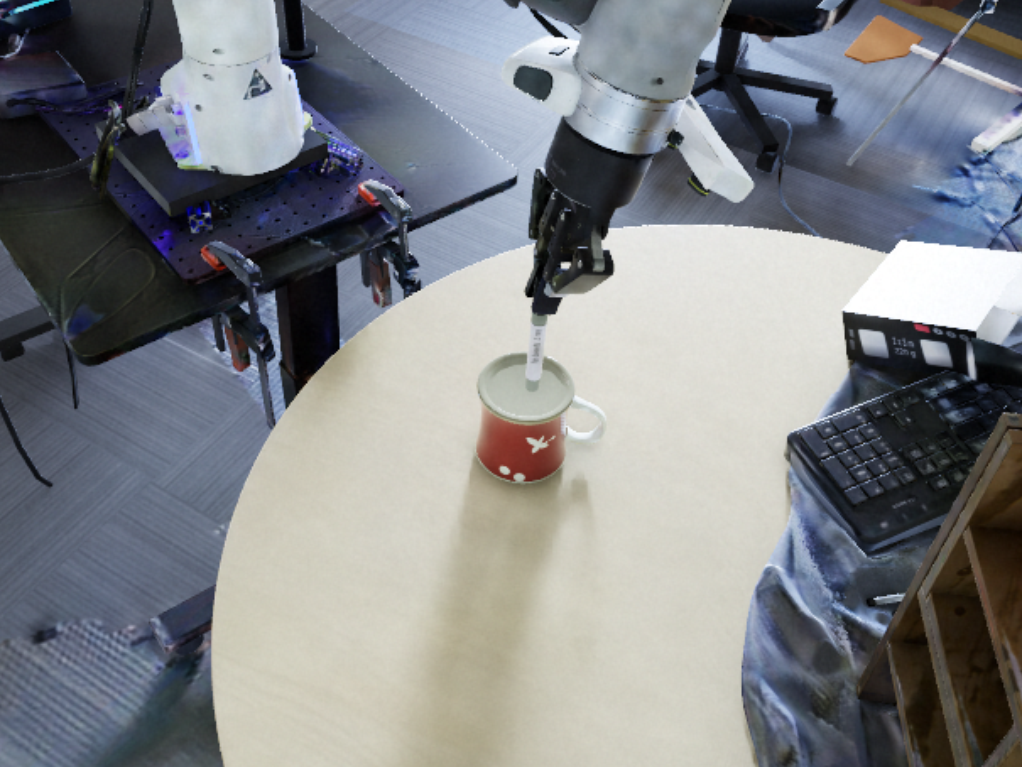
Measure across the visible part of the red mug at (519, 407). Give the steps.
Real size ≈ 12.8 cm
Endpoints: (487, 363), (561, 464)
Size in the image = √((561 - 487)² + (464 - 363)²) = 125 px
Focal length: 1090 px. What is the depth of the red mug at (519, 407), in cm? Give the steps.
Distance from the camera = focal length · real size / size in the image = 1090 · 12.8 / 125 = 111.6 cm
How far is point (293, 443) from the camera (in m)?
1.107
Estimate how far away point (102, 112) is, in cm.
148.5
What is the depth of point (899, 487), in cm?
105.2
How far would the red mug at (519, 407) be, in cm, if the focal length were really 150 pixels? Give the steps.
Distance from the camera = focal length · real size / size in the image = 150 · 12.8 / 125 = 15.4 cm
